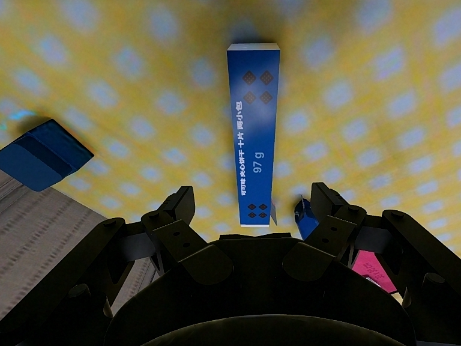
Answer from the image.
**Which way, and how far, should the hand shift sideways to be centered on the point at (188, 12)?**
6.0 centimeters left, approximately.

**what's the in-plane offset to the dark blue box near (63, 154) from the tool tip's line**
I'd say 24.1 centimeters left and 0.1 centimeters up.

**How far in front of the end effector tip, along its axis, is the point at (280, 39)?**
10.1 centimeters ahead.

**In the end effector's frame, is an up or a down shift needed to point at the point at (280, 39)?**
Shift up.

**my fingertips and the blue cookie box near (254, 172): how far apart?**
10.5 centimeters away.

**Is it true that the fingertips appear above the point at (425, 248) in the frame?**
Yes.

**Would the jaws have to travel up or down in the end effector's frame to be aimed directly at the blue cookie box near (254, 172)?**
It's down in the gripper's frame.

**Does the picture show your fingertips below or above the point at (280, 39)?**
In the picture, the fingertips are below the point at (280, 39).

